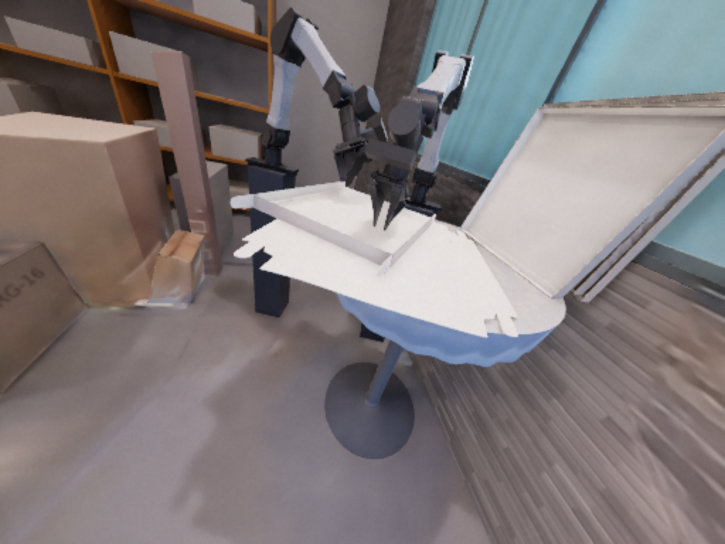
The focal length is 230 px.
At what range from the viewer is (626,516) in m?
0.44

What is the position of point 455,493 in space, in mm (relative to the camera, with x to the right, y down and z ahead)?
(329, 787, 806)

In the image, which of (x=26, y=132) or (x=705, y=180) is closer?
(x=705, y=180)

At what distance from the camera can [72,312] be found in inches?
39.99

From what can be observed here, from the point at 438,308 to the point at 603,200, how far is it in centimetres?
42.7

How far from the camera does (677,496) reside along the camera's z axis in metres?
0.39

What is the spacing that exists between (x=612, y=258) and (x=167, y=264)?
1.52 meters

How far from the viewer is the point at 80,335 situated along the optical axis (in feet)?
3.22

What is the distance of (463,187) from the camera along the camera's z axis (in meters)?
0.93

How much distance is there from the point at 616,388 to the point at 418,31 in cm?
193.8

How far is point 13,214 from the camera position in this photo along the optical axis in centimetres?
87.6

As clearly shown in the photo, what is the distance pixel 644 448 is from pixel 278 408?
101.7 cm

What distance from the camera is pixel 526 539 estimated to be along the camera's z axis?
620 millimetres

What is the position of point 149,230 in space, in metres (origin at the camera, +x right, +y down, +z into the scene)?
(-1.082, -0.212, 1.152)

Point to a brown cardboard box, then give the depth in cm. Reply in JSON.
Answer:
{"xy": [173, 268], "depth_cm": 108.0}

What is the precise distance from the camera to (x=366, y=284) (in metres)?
0.38

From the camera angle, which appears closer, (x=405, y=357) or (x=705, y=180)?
(x=705, y=180)

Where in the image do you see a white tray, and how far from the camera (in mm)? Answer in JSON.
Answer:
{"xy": [646, 157], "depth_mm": 414}

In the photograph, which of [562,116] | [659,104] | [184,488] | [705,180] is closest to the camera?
[705,180]
